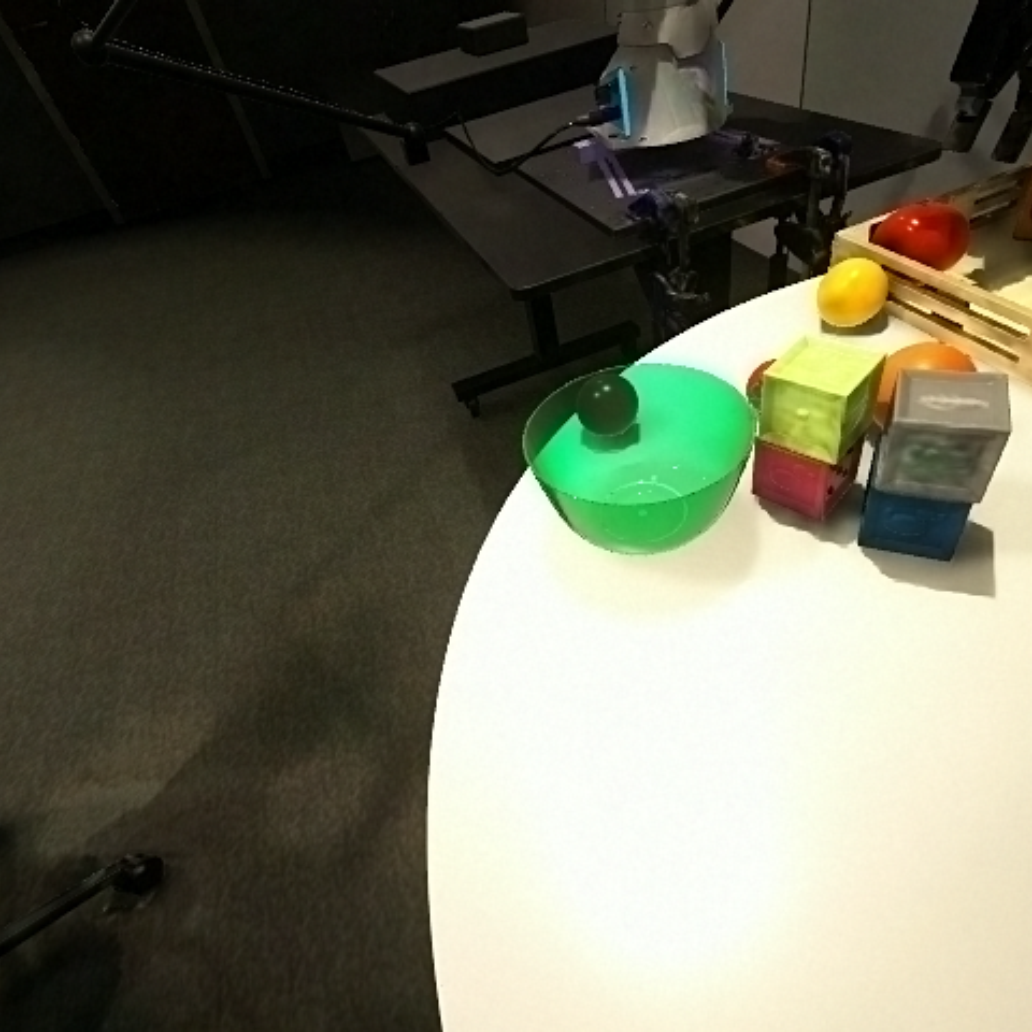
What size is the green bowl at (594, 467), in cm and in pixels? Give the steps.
Real size ≈ 14.9 cm
Opposite edges: (524, 459), (747, 459)
Apparent size = 747 - 524 = 223 px
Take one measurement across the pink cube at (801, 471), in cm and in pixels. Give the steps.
Real size ≈ 7.8 cm
Opposite edges: (753, 468), (857, 476)
Apparent size = √((857 - 753)² + (476 - 468)²) = 104 px
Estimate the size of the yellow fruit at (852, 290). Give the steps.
Real size ≈ 6.0 cm
Opposite edges: (852, 258), (852, 326)
Apparent size = 326 - 258 = 68 px
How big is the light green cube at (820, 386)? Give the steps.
Real size ≈ 7.6 cm
Opposite edges: (805, 455), (831, 339)
Apparent size = √((831 - 805)² + (455 - 339)²) = 119 px
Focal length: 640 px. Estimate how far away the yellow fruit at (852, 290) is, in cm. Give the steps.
Depth = focal length · real size / apparent size = 640 · 6.0 / 68 = 56.5 cm
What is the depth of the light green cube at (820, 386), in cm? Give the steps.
Depth = focal length · real size / apparent size = 640 · 7.6 / 119 = 40.9 cm
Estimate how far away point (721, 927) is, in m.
0.29
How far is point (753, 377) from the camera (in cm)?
52.1
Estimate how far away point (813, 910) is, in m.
0.29
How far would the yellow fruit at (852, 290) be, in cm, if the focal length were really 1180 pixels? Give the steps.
Depth = focal length · real size / apparent size = 1180 · 6.0 / 68 = 104.1 cm
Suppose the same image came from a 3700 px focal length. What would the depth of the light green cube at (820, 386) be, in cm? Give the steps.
Depth = focal length · real size / apparent size = 3700 · 7.6 / 119 = 236.3 cm
